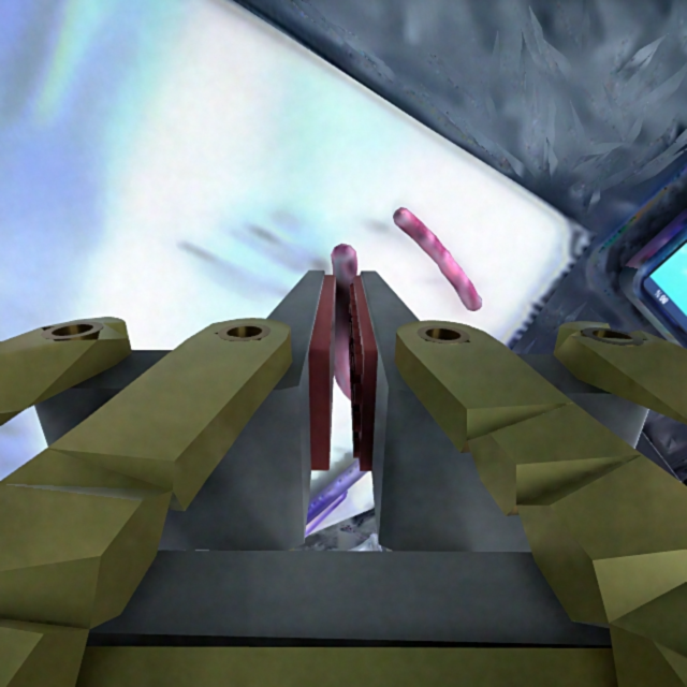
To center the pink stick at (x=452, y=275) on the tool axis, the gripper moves 1.6 inches right and 0.2 inches up.
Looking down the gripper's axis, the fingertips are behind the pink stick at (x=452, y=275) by 1.3 inches.
